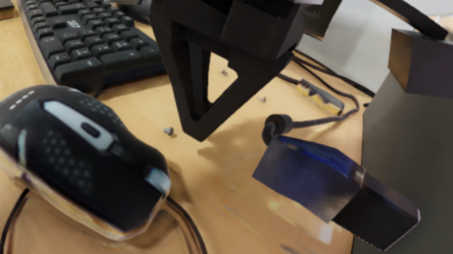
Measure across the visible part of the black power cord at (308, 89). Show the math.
Actual size ≈ 8.6 cm
Edges: (286, 75), (341, 112)
Apparent size = √((341 − 286)² + (112 − 75)²) = 66 px
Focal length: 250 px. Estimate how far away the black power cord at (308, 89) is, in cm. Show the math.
Distance = focal length × actual size / apparent size = 250 × 8.6 / 66 = 32.6 cm
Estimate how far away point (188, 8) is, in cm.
9.0
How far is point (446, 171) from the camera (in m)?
0.089
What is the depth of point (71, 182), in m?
0.076
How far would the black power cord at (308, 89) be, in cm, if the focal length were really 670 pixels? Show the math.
Distance = focal length × actual size / apparent size = 670 × 8.6 / 66 = 87.3 cm
